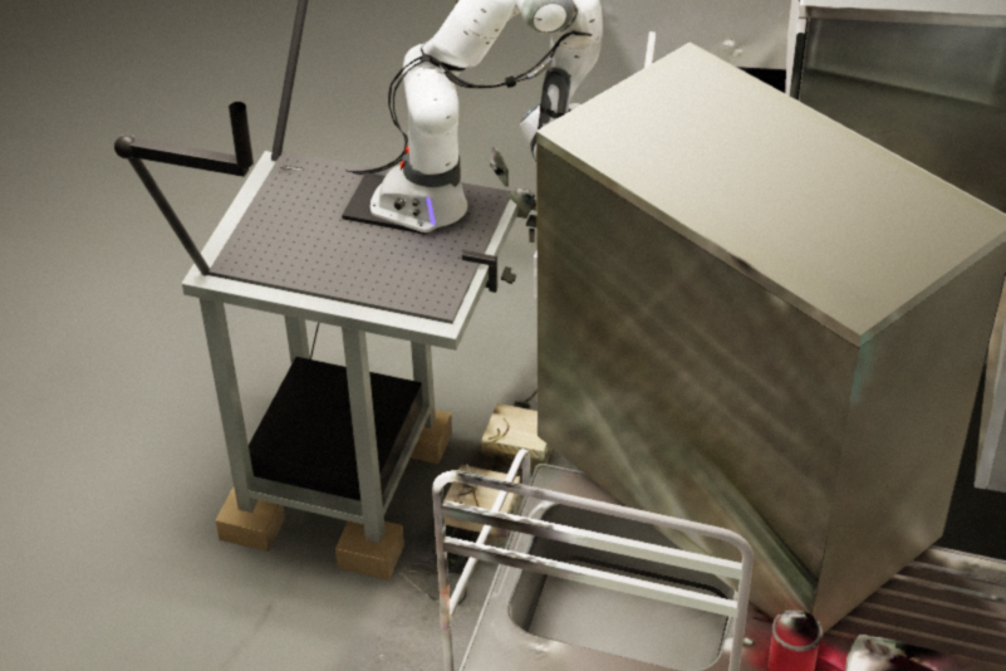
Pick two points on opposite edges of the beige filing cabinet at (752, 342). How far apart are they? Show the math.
Real span ≈ 84.8 cm
Opposite edges: (536, 224), (961, 456)
Apparent span = √((961 - 536)² + (456 - 224)²) = 484 px
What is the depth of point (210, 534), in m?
4.561
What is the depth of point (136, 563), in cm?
450.7
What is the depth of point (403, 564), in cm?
444.2
